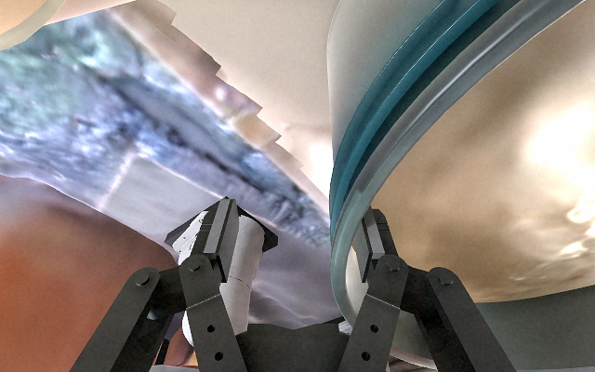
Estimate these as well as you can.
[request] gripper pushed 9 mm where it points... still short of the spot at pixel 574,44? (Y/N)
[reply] Y.
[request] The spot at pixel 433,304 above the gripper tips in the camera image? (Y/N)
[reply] N.
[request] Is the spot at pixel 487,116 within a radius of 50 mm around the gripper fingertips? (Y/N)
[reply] N.
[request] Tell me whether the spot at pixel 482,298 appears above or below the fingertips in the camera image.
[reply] Below.
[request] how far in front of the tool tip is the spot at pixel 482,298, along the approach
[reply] Around 29 mm.
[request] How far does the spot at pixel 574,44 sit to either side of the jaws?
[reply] Right: 120 mm.
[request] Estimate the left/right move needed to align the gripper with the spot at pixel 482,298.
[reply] Right: 170 mm.
